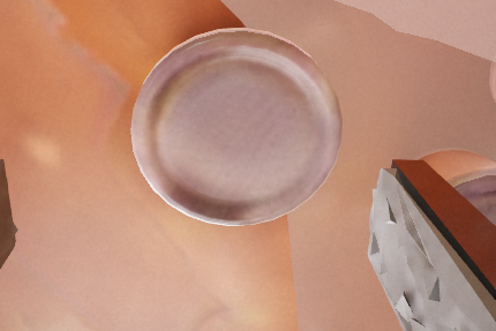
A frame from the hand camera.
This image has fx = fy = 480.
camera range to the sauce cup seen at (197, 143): 9.4 centimetres
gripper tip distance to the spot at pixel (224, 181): 2.7 centimetres
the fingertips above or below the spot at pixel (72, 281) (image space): above
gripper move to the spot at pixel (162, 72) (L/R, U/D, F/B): 0.6 centimetres to the left, 1.4 centimetres up, 2.3 centimetres forward
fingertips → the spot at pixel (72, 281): 8.4 centimetres
